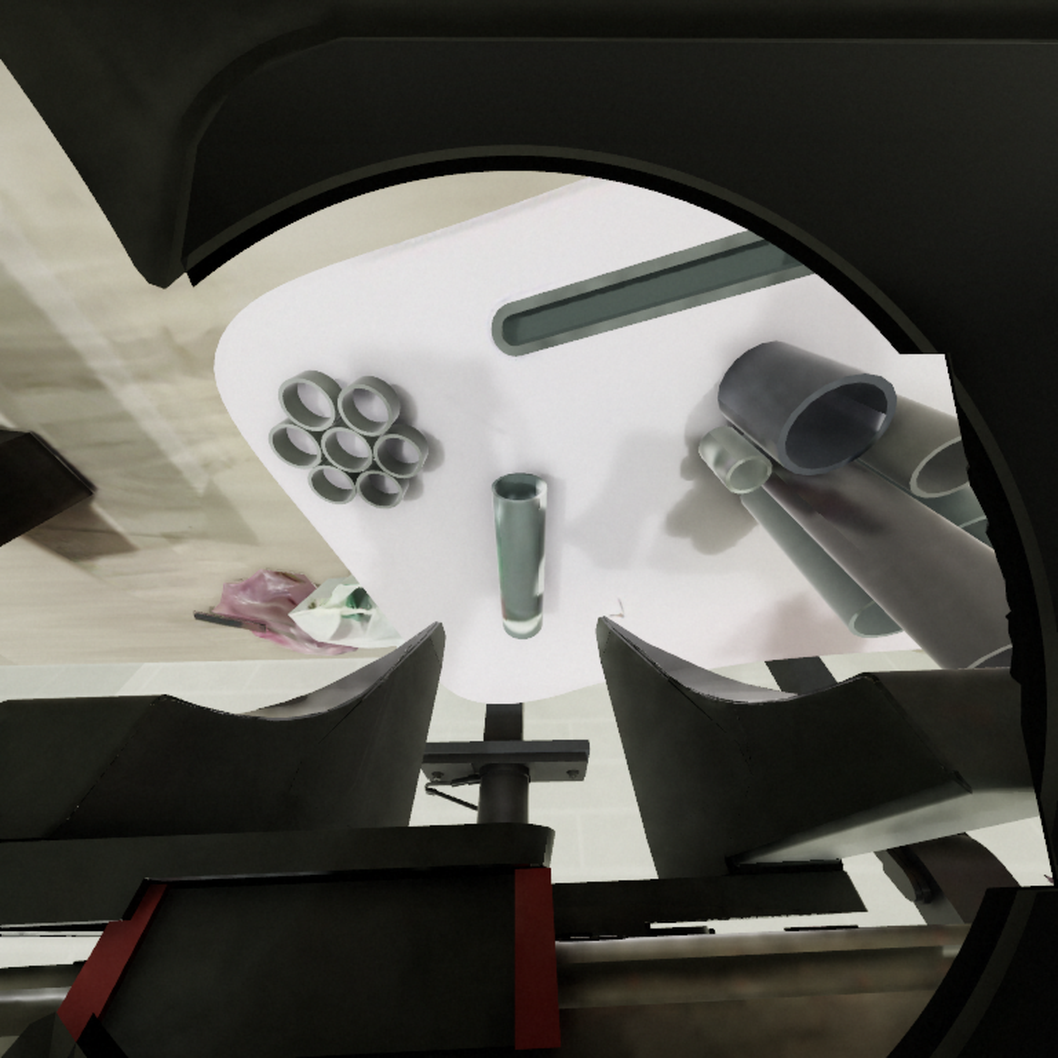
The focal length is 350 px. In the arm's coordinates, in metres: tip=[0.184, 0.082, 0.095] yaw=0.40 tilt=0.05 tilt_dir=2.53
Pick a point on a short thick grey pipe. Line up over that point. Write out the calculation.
Short thick grey pipe: pixel (817, 416)
Going straight down, the gripper lands at: (521, 519)
Offset right in the image ≈ 0.139 m
Offset up in the image ≈ 0.055 m
Image right, in the arm's axes = (cos(yaw), sin(yaw)) = (cos(0.40), sin(0.40)) = (0.921, 0.389)
Image up, in the arm's axes = (-sin(yaw), cos(yaw)) = (-0.389, 0.921)
Move = offset right × image right + offset up × image up = 0.139 × (0.921, 0.389) + 0.055 × (-0.389, 0.921) = (0.107, 0.105) m
Goal = tip + move = (0.184, 0.082) + (0.107, 0.105) = (0.291, 0.187) m
Length of the move = √(0.107² + 0.105²) = 0.150 m
Already lined up (within 0.02 m)? 0.150 ≥ 0.02, so no
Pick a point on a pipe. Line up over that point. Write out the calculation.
Pipe: pixel (526, 507)
Going straight down, the gripper lands at: (521, 519)
Offset right in the image ≈ 0.003 m
Offset up in the image ≈ 0.007 m
Image right, in the arm's axes = (cos(yaw), sin(yaw)) = (cos(0.40), sin(0.40)) = (0.921, 0.389)
Image up, in the arm's axes = (-sin(yaw), cos(yaw)) = (-0.389, 0.921)
Move = offset right × image right + offset up × image up = 0.003 × (0.921, 0.389) + 0.007 × (-0.389, 0.921) = (0.000, 0.008) m
Goal = tip + move = (0.184, 0.082) + (0.000, 0.008) = (0.184, 0.090) m
Length of the move = √(0.000² + 0.008²) = 0.008 m
Already lined up (within 0.02 m)? 0.008 < 0.02, so yes
